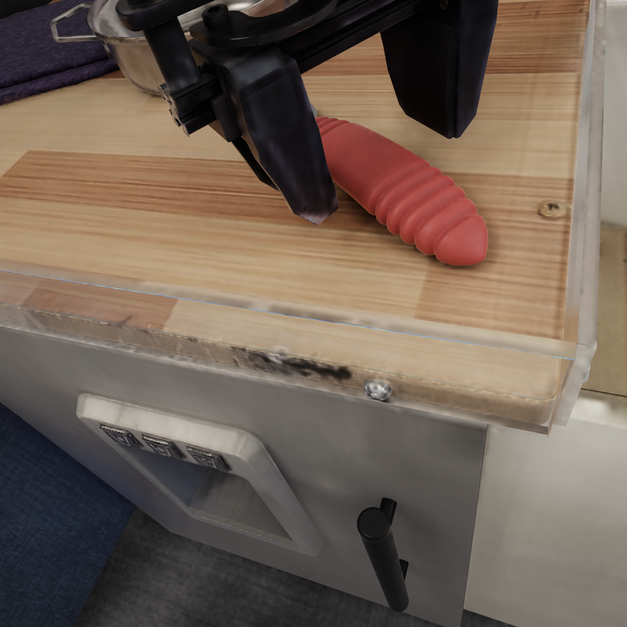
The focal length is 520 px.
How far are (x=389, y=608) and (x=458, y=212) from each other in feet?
1.792

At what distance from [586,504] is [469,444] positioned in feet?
0.329

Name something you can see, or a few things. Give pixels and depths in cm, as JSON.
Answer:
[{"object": "fork", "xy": [390, 183], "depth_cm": 15.0}]

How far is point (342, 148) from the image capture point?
16.3cm

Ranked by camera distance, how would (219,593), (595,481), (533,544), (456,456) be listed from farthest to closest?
(219,593)
(533,544)
(595,481)
(456,456)

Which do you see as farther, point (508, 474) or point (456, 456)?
point (508, 474)

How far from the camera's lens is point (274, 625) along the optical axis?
57.3 cm

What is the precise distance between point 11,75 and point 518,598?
1.642 ft

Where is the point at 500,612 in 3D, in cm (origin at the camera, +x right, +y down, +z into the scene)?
(17.2, 27.5, 48.1)

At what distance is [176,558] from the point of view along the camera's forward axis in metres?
0.638

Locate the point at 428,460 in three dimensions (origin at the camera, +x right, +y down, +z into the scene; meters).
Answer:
(0.047, 0.060, 0.214)

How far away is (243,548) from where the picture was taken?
0.547 m

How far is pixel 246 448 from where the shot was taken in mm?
260

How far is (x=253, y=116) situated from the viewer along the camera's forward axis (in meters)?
0.114

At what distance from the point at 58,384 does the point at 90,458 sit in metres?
0.162

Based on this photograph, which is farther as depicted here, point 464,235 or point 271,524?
point 271,524

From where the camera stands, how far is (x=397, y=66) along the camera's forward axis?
15.5 centimetres

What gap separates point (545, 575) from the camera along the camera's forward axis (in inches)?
13.79
